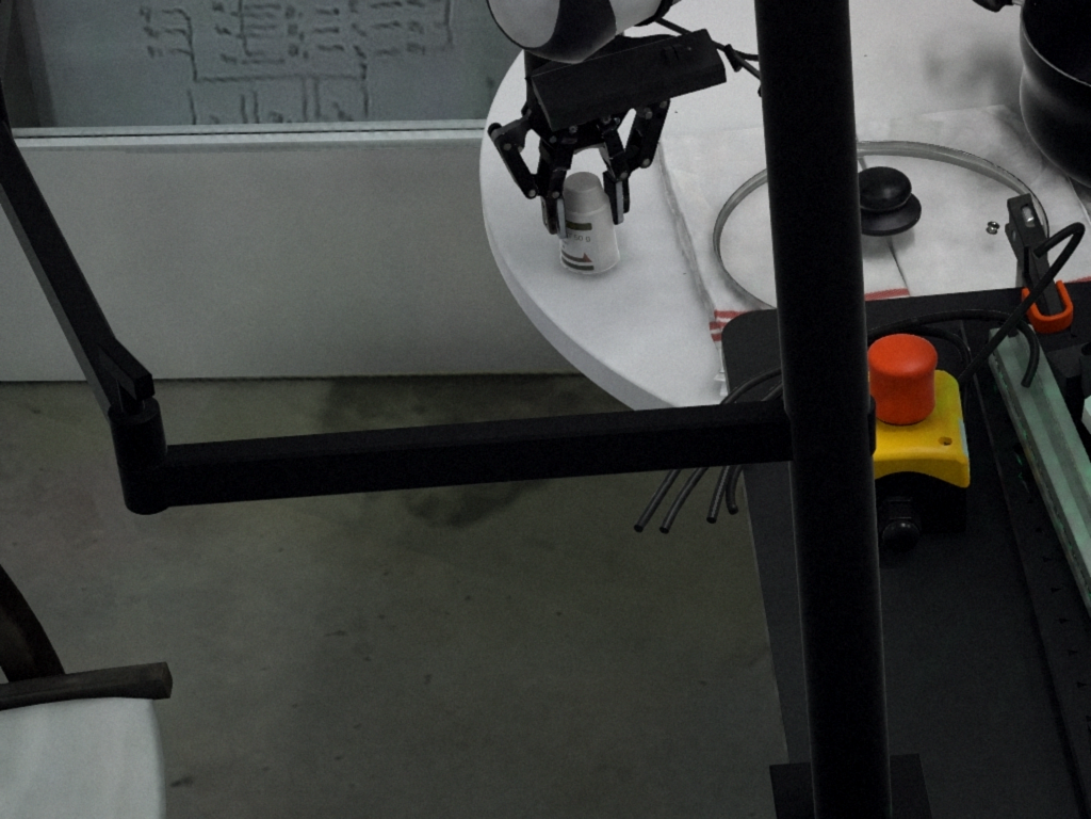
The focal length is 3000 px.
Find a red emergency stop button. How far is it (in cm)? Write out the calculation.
Pixel: (912, 356)
Opposite edges: (901, 333), (906, 423)
Apparent size = √((906 − 901)² + (423 − 333)²) = 90 px
True size ≈ 4.9 cm
Depth = focal length × true size ÷ apparent size = 3000 × 4.9 ÷ 90 = 163.3 cm
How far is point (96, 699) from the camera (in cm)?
233.6
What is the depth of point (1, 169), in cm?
148.4
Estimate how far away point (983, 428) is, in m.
1.729
